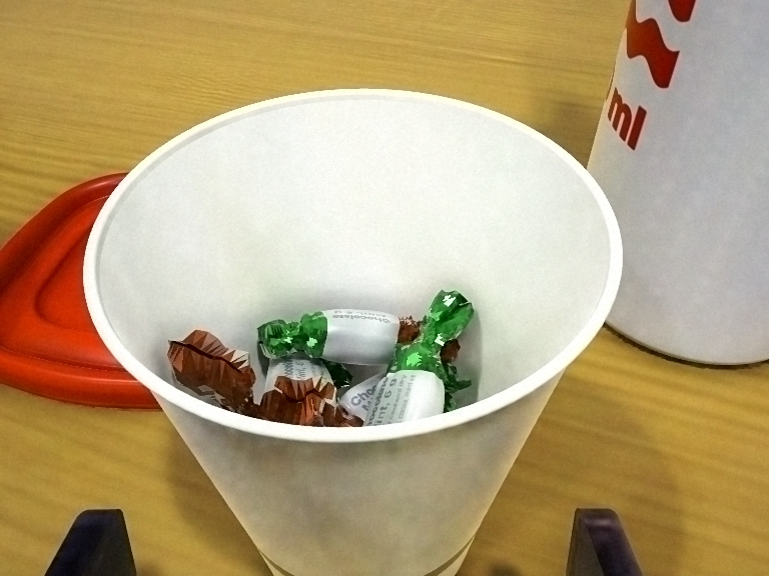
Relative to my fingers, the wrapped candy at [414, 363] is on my right.
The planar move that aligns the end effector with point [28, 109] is 0.178 m to the left and 0.039 m up.
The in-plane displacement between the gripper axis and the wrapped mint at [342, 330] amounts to 0.003 m to the left and 0.025 m up.
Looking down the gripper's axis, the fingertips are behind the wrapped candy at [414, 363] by 0.021 m.
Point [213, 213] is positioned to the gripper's left.
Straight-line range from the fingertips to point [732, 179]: 0.128 m.
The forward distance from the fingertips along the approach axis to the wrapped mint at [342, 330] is 0.028 m.
